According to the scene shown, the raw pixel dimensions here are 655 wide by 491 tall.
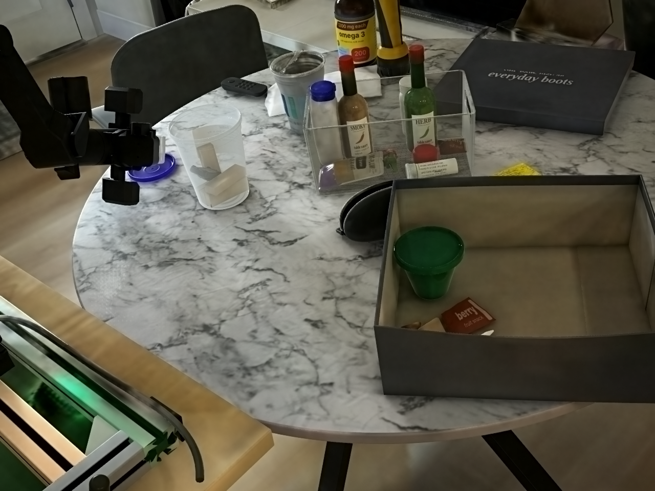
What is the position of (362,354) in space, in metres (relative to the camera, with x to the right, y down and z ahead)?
(0.043, 0.132, 0.889)

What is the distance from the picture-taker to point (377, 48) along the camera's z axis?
5.232 ft

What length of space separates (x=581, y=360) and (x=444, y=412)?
159 millimetres

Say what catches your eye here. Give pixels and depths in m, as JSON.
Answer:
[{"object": "translucent container", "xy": [198, 142], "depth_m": 1.087}, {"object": "snack packet", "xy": [464, 316], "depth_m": 0.905}, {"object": "green round lid tub", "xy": [432, 244], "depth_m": 0.926}, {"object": "red capped sauce bottle", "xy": [354, 110], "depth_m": 1.163}, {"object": "dark grey flat box lid", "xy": [511, 68], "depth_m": 1.365}]

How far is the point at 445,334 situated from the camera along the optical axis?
0.74 meters

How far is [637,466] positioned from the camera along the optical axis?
152.8cm

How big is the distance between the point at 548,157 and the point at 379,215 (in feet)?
1.12

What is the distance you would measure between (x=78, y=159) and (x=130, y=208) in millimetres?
190

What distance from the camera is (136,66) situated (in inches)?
69.59

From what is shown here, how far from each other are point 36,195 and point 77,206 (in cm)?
22.5

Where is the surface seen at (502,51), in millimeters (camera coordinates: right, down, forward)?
(340, -376, 1424)

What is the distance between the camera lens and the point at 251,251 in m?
1.08

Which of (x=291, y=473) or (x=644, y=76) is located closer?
(x=644, y=76)

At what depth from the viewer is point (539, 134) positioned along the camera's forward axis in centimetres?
123.0

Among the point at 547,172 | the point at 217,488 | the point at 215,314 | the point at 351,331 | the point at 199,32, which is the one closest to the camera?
the point at 217,488

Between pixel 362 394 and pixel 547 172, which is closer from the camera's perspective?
pixel 362 394

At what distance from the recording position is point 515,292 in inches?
36.84

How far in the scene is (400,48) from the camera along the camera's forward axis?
1.44 meters
